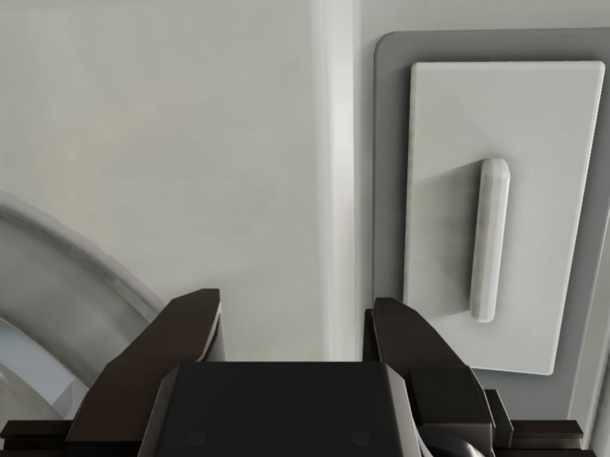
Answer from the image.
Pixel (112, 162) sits 18cm from the camera.
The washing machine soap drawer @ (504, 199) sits 16cm from the camera.
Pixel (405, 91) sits 17cm from the camera.
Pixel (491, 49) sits 16cm from the camera.
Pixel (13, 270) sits 19cm from the camera.
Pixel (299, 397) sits 6cm from the camera.
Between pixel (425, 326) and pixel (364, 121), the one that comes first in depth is pixel (425, 326).
